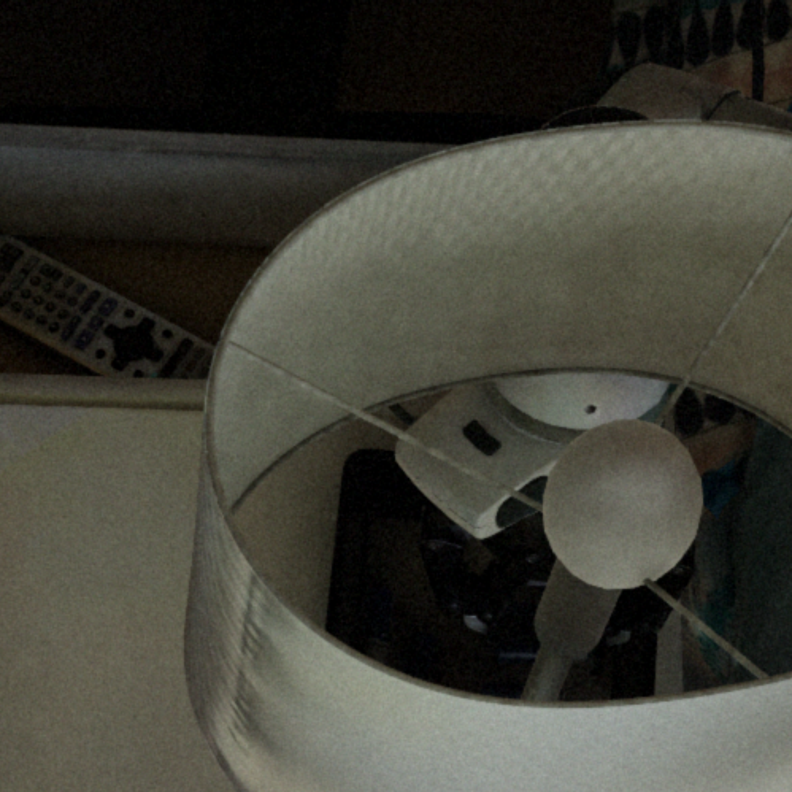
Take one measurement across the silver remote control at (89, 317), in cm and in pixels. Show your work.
Actual span: about 5.1 cm
Opposite edges: (68, 358), (106, 288)
Span in pixels = sqrt((106 - 68)^2 + (358 - 288)^2) = 80 px
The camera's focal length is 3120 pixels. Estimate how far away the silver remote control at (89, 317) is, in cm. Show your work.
Depth = focal length * actual span / span in pixels = 3120 * 5.1 / 80 = 198.9 cm
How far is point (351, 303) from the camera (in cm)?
118.9
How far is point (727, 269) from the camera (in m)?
1.225
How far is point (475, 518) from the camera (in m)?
1.440
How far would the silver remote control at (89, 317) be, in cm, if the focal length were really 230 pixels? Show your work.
Depth = focal length * actual span / span in pixels = 230 * 5.1 / 80 = 14.7 cm
